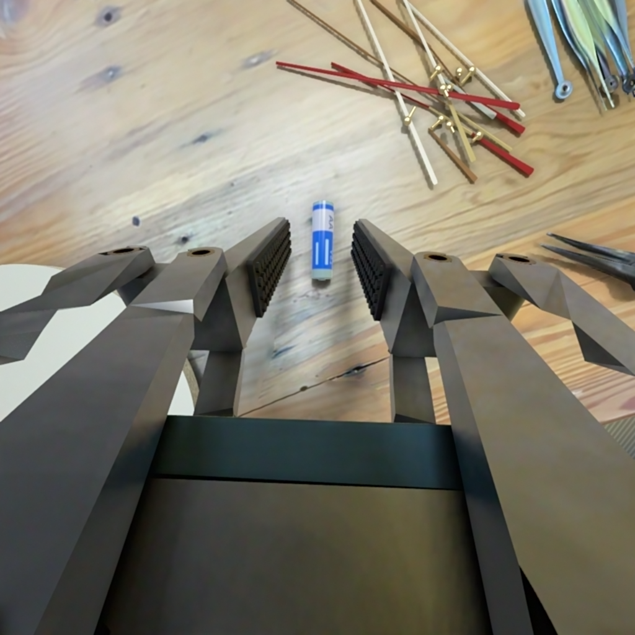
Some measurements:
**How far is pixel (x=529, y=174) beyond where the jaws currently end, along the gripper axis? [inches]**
1.6 inches.

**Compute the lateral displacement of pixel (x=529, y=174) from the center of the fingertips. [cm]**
13.6 centimetres to the right.

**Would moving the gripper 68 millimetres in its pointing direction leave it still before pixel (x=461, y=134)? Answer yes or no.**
no

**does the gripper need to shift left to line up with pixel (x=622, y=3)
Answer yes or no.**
no

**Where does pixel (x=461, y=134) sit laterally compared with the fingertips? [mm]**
87 millimetres to the right or so.

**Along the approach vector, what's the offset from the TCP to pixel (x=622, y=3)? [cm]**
Around 7.5 centimetres forward.

